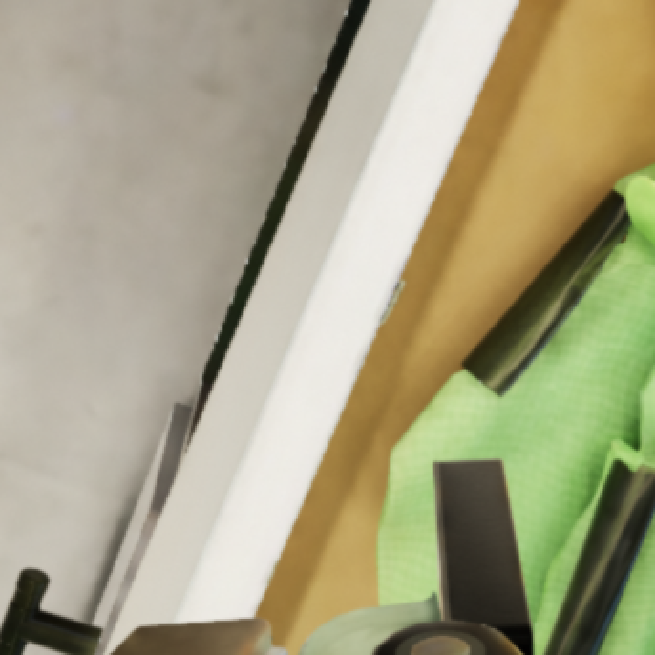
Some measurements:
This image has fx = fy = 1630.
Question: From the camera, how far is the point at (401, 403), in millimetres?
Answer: Depth: 350 mm.

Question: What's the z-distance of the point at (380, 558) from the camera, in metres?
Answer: About 0.359 m.

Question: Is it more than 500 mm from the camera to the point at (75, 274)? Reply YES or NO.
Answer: YES

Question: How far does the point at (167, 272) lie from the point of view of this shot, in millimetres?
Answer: Around 848 mm.

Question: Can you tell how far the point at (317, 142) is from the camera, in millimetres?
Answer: It's about 392 mm away.

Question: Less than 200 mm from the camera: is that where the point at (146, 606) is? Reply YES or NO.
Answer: NO

